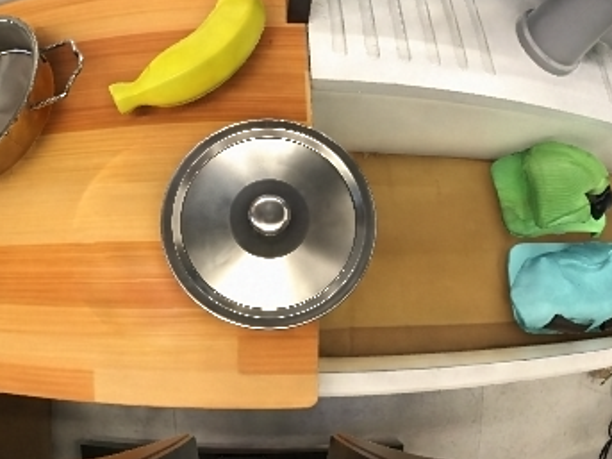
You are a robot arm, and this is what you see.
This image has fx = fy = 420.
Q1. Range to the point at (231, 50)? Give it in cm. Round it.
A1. 18 cm

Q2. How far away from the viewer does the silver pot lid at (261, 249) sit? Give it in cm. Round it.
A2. 18 cm

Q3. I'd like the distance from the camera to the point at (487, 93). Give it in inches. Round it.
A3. 9 in

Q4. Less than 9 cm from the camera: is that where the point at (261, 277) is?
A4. no

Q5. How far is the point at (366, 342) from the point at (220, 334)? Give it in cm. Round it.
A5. 12 cm

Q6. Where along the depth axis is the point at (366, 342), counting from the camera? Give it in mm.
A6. 264 mm

